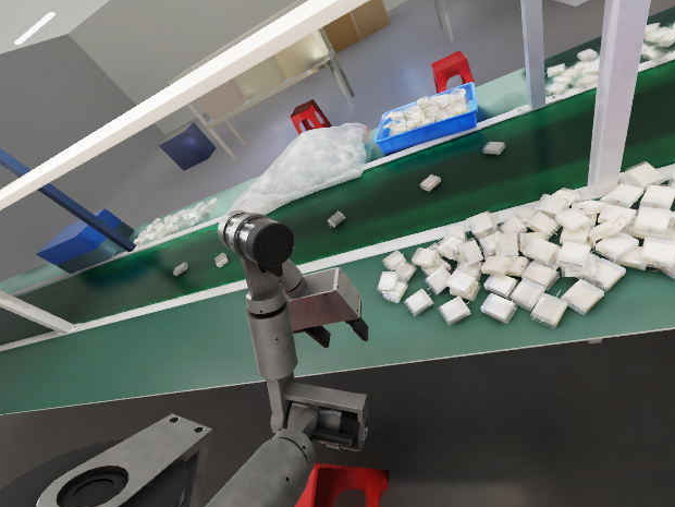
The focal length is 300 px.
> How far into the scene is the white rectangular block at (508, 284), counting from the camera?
0.572 metres.
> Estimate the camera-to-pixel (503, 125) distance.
0.912 metres.
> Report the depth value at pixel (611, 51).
0.410 metres.
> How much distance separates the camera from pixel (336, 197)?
1.124 metres.
